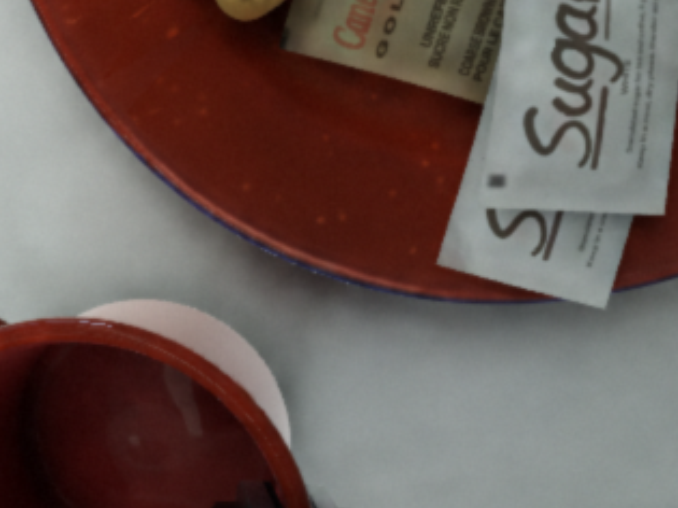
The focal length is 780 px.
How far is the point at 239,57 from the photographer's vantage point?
21.3 centimetres

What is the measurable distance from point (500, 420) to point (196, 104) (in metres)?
0.125

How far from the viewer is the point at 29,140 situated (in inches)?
8.75

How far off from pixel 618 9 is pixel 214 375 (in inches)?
5.58

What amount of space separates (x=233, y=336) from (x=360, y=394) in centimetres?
5.3

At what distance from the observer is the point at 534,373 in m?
0.240

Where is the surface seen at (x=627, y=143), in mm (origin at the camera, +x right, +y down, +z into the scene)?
(65, -24, 215)

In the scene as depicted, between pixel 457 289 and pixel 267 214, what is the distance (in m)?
0.052

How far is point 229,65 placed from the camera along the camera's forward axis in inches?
8.32

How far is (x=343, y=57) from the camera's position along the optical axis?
22.4 cm

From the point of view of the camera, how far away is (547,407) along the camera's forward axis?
0.241 meters

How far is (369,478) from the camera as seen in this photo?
9.39 inches

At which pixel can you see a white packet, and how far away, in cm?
(575,102), 21.5 cm

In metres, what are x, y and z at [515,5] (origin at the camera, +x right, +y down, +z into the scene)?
(0.040, -0.059, 0.221)

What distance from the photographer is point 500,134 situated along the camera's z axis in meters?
0.215
